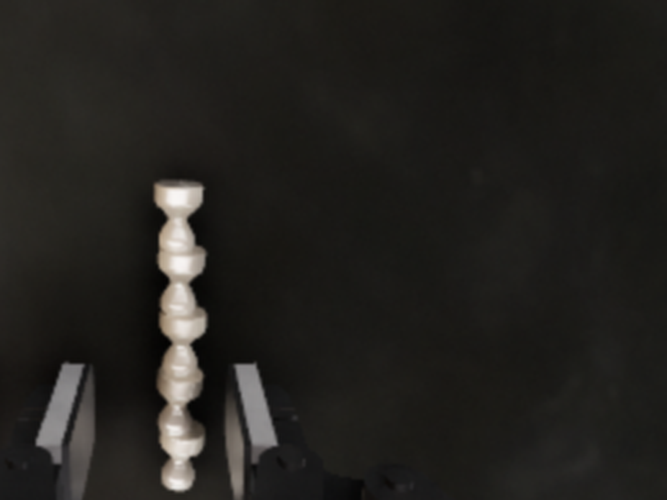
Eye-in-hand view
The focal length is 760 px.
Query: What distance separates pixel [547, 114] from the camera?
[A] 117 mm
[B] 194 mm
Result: B
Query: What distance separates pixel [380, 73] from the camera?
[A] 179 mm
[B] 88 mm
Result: A
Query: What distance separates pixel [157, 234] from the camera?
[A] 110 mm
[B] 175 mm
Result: B
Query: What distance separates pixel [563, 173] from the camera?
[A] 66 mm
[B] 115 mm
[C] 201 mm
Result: C
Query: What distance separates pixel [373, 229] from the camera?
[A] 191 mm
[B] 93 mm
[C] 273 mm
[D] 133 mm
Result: A
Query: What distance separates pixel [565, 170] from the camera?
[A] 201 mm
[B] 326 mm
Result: A
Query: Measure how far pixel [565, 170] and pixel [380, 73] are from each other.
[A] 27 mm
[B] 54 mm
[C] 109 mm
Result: B
